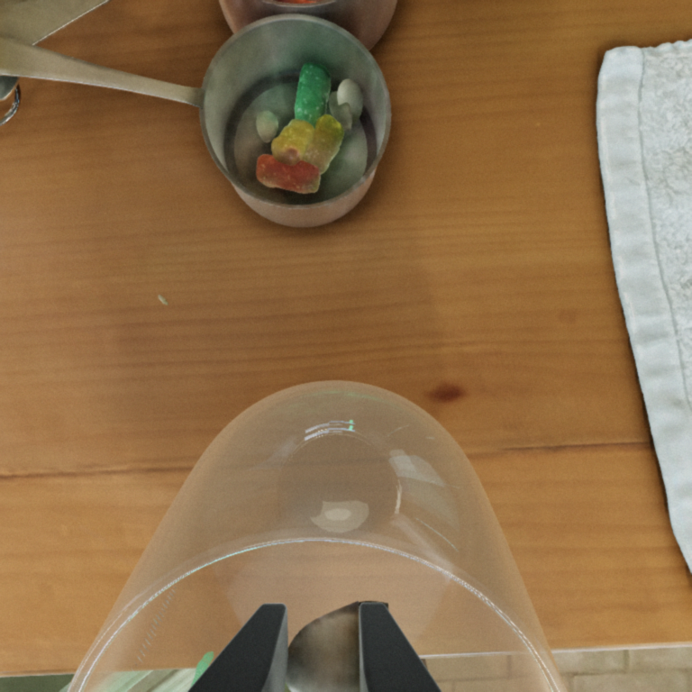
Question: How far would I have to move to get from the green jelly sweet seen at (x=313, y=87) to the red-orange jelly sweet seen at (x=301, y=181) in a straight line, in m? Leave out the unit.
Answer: 0.034

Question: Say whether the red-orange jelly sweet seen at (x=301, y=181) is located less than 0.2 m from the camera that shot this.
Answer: yes

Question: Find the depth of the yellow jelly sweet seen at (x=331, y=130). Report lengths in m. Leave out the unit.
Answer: 0.146

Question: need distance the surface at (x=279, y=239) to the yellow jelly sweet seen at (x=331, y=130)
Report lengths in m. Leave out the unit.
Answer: 0.044

